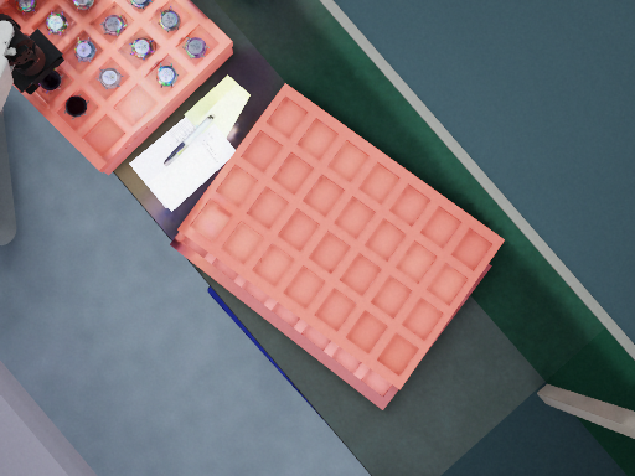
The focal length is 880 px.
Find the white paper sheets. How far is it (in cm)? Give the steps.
Pixel: (182, 172)
Edges: (149, 188), (219, 130)
Size in the image = sqrt((219 - 149)^2 + (188 - 130)^2) = 91 px
Real size ≈ 18.6 cm
Depth = focal length * real size / size in the image = 880 * 18.6 / 91 = 179.9 cm
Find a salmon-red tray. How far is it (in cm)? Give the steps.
Pixel: (342, 254)
Edges: (230, 156), (452, 314)
Size in the image = sqrt((452 - 230)^2 + (314 - 156)^2) = 272 px
Real size ≈ 54.2 cm
Depth = focal length * real size / size in the image = 880 * 54.2 / 272 = 175.4 cm
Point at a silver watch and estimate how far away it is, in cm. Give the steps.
Pixel: (114, 21)
Edges: (99, 25), (127, 25)
Size in the image = 127 - 99 = 28 px
Real size ≈ 5.6 cm
Depth = focal length * real size / size in the image = 880 * 5.6 / 28 = 176.0 cm
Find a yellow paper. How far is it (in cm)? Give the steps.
Pixel: (230, 102)
Edges: (205, 94), (234, 122)
Size in the image = sqrt((234 - 205)^2 + (122 - 94)^2) = 40 px
Real size ≈ 8.4 cm
Depth = focal length * real size / size in the image = 880 * 8.4 / 40 = 184.8 cm
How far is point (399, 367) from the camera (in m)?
1.746
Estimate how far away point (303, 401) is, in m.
2.551
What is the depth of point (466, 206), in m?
1.820
